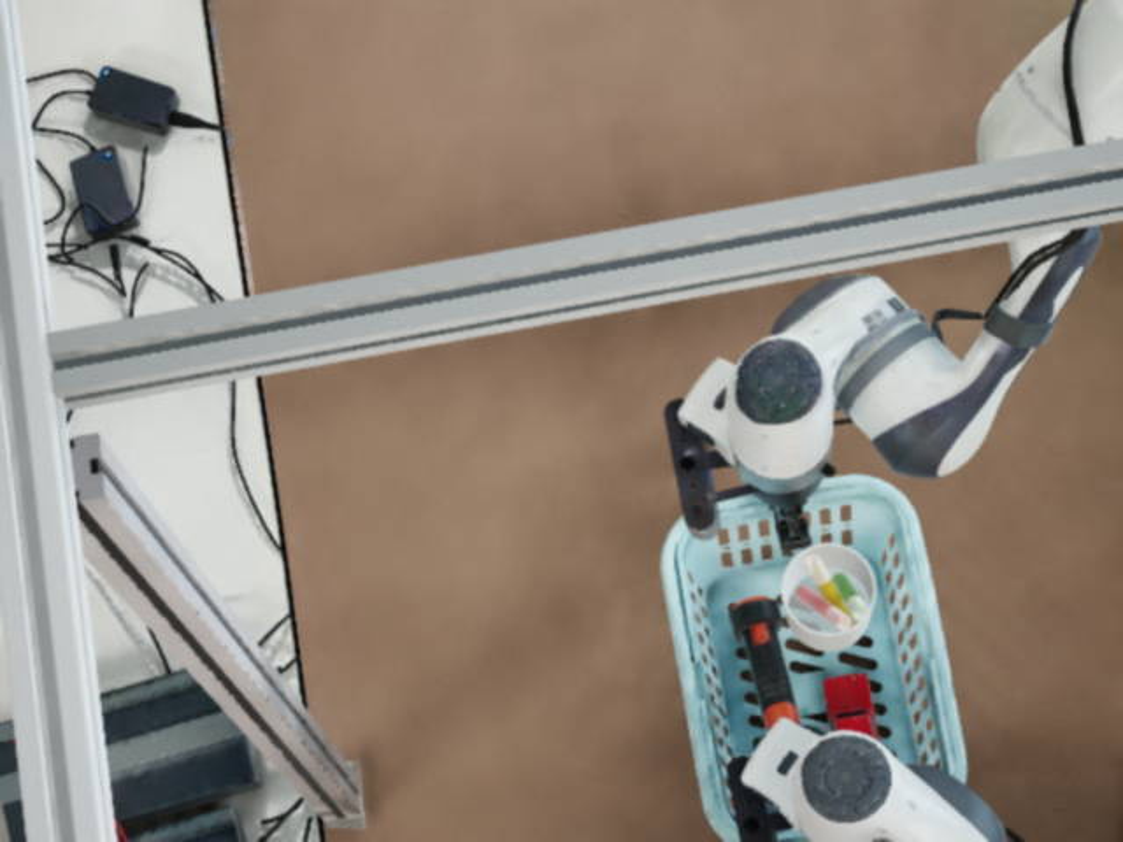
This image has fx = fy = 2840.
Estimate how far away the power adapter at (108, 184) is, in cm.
289.4
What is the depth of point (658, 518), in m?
2.78
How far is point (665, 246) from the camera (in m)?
1.57
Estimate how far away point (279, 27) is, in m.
2.96
